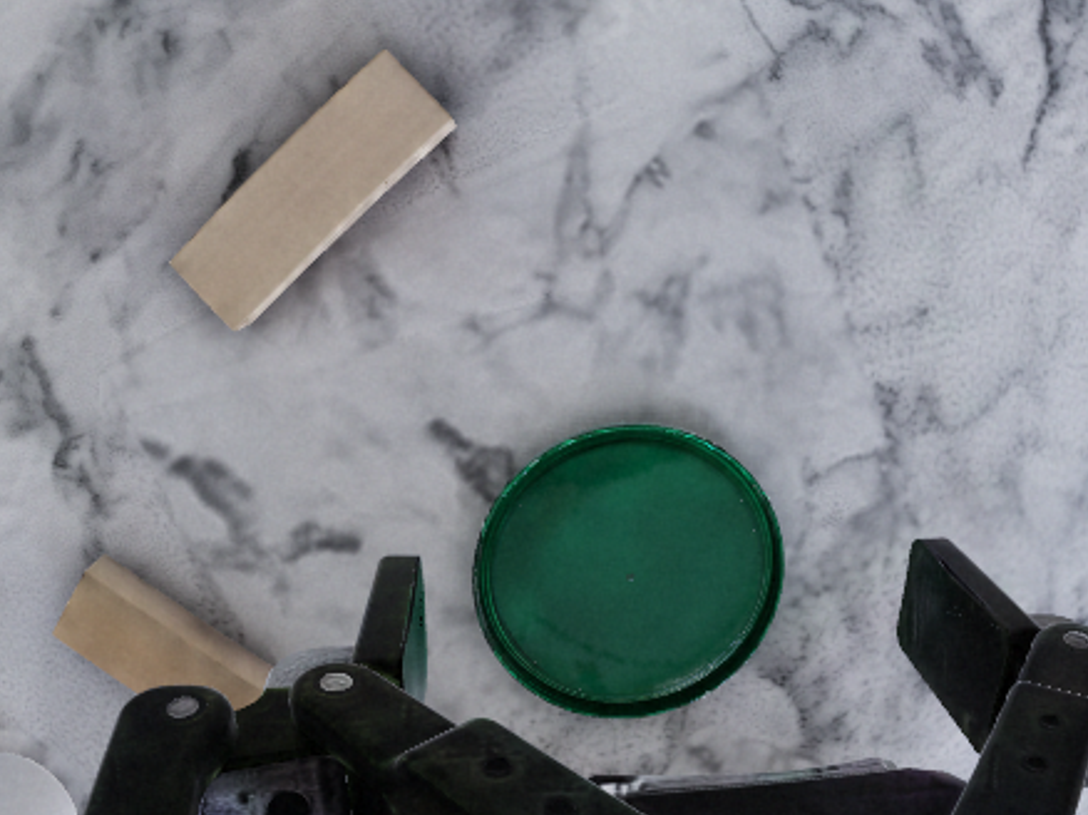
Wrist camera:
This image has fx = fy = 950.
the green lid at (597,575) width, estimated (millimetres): 89
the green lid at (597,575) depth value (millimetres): 258
